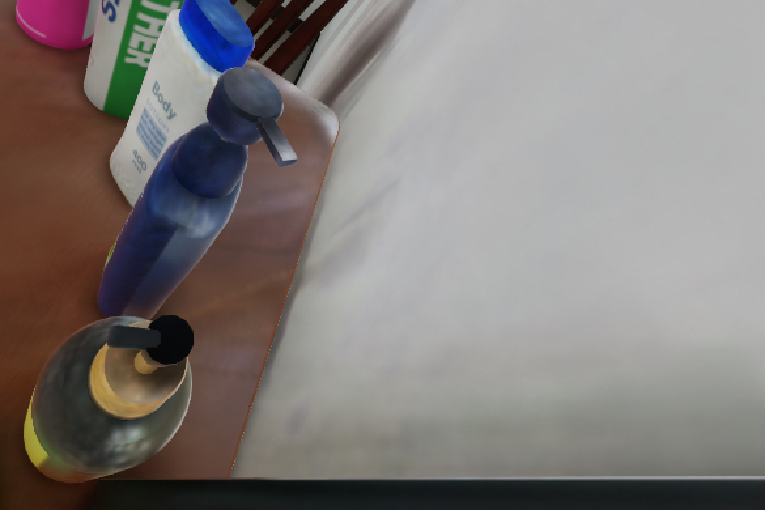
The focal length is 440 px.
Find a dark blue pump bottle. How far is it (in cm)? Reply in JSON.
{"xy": [179, 224], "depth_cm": 22.0}
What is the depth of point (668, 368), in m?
0.124
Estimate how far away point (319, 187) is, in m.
0.527
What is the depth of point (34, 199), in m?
0.351
